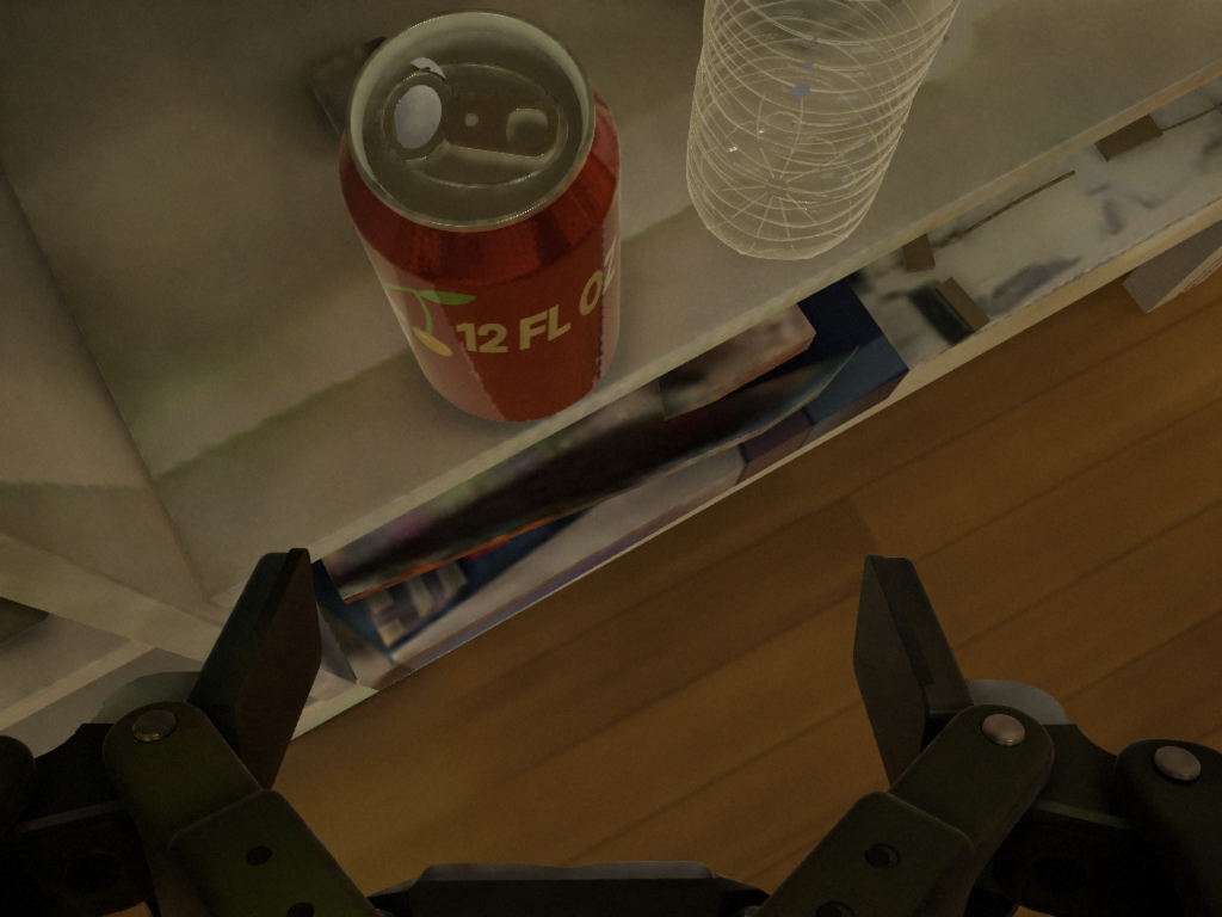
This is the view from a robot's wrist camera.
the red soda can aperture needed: 6.1 centimetres
